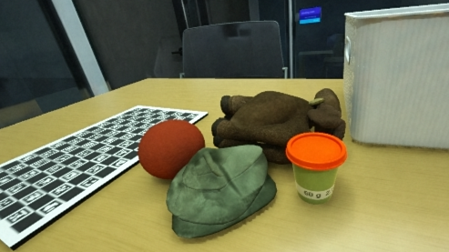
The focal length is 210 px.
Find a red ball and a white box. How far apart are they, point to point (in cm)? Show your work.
Red ball: at (171, 151), depth ≈ 23.6 cm
White box: at (406, 59), depth ≈ 23.2 cm
Gap across the image ≈ 27.6 cm
Depth gap = 23.6 - 23.2 = 0.4 cm
Distance = sqrt(gap across the image^2 + depth gap^2) = sqrt(27.6^2 + 0.4^2) = 27.6 cm
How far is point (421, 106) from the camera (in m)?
0.25
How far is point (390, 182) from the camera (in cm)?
23.2
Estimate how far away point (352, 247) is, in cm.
17.2
